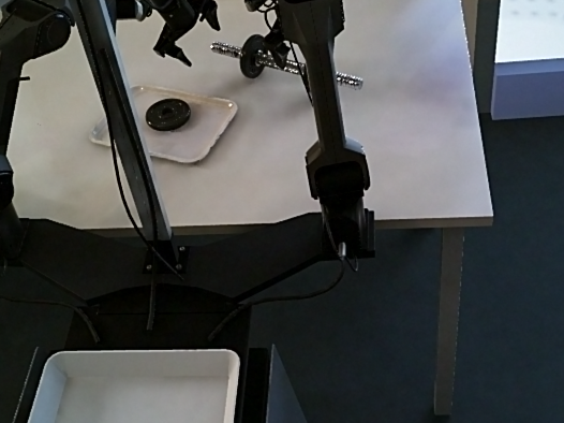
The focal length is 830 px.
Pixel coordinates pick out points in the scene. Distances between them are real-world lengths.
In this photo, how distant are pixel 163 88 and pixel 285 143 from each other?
0.32 metres

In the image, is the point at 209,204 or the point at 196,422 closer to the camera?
the point at 196,422

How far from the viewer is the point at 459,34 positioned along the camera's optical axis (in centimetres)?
181.4

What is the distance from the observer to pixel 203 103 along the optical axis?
1.73 metres

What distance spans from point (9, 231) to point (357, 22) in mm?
914

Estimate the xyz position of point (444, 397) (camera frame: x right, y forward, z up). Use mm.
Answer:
(387, 1941, -443)

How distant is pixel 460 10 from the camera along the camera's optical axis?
6.171ft

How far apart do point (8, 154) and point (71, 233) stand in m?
0.32

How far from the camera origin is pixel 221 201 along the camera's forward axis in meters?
1.53

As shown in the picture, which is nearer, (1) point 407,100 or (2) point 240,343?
(2) point 240,343

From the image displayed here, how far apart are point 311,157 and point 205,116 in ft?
1.53

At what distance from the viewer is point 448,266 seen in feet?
5.26

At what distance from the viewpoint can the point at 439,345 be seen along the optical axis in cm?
179.1

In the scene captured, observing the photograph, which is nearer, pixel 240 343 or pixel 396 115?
pixel 240 343

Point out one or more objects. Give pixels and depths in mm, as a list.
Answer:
- black plate (177, 121): 1677 mm

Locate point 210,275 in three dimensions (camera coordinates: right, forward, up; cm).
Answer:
(-11.9, 138.2, -10.7)

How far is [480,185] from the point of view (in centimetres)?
148.3

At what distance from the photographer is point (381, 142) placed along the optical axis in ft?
5.23
